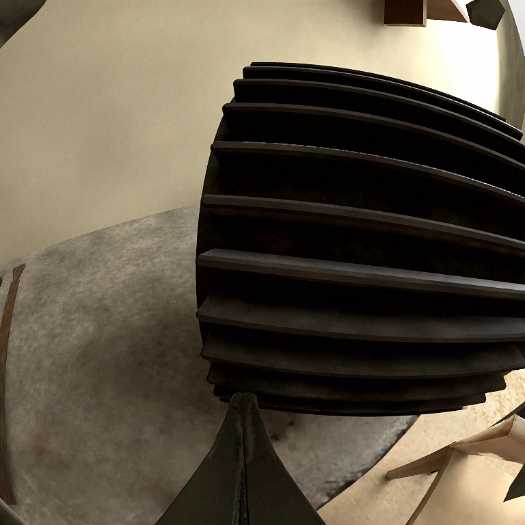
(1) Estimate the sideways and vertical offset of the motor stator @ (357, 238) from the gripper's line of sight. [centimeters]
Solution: 4.3 cm to the right / 5.7 cm up
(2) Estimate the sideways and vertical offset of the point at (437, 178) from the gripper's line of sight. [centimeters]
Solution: 6.9 cm to the right / 8.3 cm up
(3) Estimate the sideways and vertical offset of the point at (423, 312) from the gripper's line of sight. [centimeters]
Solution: 7.5 cm to the right / 2.9 cm up
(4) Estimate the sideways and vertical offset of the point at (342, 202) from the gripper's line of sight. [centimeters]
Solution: 3.8 cm to the right / 6.9 cm up
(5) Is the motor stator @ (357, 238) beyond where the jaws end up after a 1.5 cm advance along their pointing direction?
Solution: Yes
